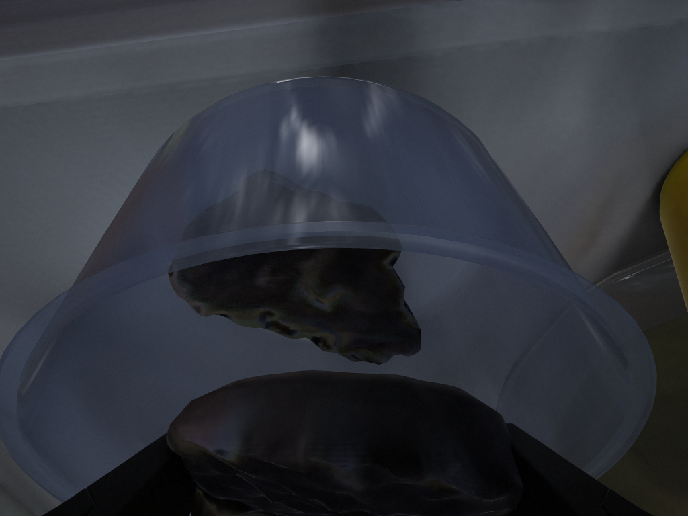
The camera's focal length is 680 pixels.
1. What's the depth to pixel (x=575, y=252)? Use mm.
About 239 millimeters.
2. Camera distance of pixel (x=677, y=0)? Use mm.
About 170 millimeters.
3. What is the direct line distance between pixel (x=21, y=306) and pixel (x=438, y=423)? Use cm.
About 17.7 centimeters.
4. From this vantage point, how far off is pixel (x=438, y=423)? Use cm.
About 13.8 centimeters.
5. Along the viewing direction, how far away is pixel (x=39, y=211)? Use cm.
About 21.4 centimeters.
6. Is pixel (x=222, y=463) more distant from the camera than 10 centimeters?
Yep.
